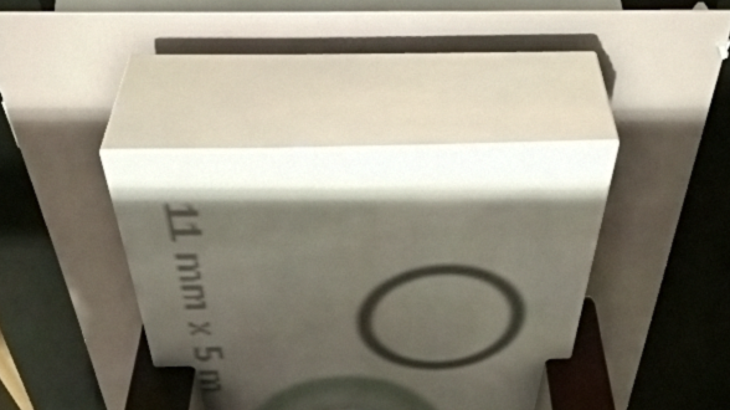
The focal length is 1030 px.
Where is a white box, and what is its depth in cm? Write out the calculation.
Location: (450, 234)
Edges: (140, 313), (580, 309)
Apparent size = sqrt((580 - 140)**2 + (313 - 309)**2) = 440 px
Actual size ~ 4.8 cm
Distance from the camera = focal length * actual size / apparent size = 1030 * 4.8 / 440 = 11.2 cm
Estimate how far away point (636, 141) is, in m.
0.12
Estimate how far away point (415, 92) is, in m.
0.10
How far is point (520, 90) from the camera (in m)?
0.10
